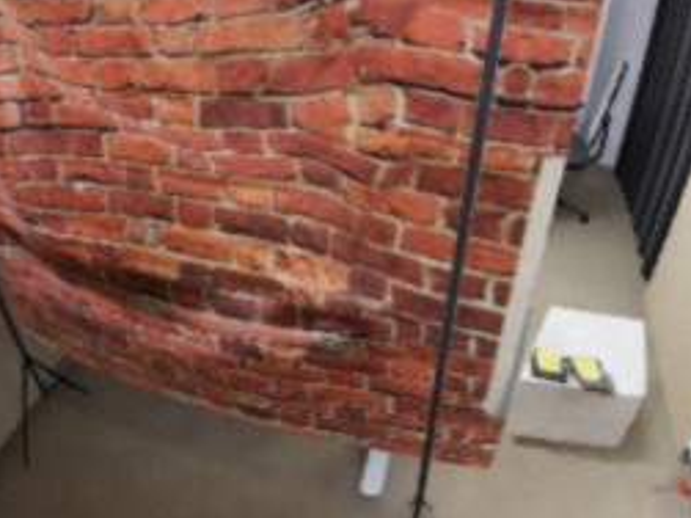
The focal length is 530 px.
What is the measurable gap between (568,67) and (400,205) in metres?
0.382

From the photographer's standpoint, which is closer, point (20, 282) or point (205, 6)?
point (205, 6)

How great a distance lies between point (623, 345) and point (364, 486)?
1093 millimetres

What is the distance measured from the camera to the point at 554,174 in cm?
81.8

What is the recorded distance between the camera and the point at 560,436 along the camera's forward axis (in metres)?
1.813

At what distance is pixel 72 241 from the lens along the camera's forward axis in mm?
1302

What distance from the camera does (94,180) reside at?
121.7 cm

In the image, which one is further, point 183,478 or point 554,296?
point 554,296

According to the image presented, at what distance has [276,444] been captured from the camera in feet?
6.110

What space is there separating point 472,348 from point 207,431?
1218mm

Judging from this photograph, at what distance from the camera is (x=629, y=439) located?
5.921 feet

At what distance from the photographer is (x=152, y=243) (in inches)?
49.31

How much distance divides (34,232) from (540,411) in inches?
68.38

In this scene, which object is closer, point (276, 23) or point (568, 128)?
point (568, 128)

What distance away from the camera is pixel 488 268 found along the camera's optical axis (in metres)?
0.968

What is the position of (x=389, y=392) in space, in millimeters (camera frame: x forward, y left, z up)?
(1259, -101, -322)

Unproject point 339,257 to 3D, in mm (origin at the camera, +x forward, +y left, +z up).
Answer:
(1099, 11, 3)
